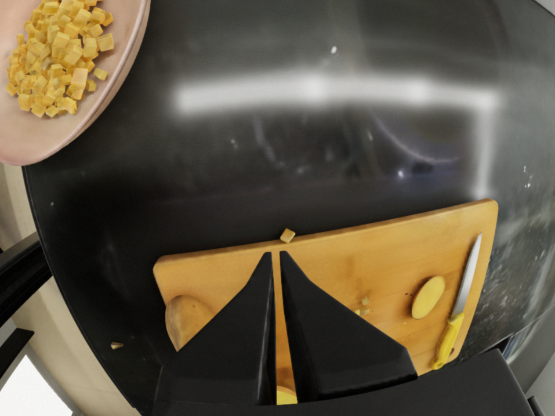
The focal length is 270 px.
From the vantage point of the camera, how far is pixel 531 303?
0.983ft

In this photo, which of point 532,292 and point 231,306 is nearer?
point 231,306

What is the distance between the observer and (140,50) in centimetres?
14.6

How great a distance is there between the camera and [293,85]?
167 mm

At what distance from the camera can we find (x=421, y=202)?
204mm

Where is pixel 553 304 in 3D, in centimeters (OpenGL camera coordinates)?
(62.0, -22.2, -33.3)

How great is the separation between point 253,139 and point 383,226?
0.385 ft

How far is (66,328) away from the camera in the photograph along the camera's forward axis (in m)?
1.149

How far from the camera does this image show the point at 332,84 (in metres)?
0.169

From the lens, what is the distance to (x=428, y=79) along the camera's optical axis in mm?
174

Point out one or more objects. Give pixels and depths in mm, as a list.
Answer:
- knife (450,331): 237 mm

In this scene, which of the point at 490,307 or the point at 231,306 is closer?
the point at 231,306

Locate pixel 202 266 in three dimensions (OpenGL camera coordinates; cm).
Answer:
(-5.5, -4.3, -18.6)

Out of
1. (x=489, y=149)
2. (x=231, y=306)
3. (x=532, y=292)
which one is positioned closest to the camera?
(x=231, y=306)

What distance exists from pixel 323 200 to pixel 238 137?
0.076 m

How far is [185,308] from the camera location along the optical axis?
0.182 meters

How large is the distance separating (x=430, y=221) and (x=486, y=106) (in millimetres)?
131
